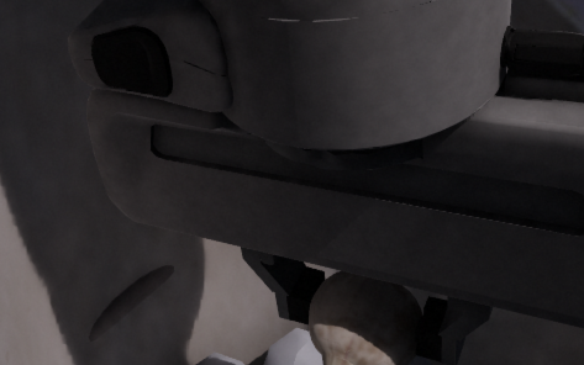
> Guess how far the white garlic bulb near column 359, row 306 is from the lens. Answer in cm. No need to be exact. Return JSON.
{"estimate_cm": 30}
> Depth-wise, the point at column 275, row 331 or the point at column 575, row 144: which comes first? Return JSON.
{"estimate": "point at column 575, row 144"}
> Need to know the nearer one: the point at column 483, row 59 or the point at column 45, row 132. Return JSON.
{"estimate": "point at column 483, row 59"}
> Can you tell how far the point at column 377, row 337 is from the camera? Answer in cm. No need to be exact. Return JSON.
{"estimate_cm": 30}
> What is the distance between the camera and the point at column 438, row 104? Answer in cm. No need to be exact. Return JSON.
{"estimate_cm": 21}
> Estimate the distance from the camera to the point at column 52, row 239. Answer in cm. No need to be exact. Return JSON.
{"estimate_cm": 33}
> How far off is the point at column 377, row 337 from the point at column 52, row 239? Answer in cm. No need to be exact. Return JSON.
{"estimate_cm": 14}
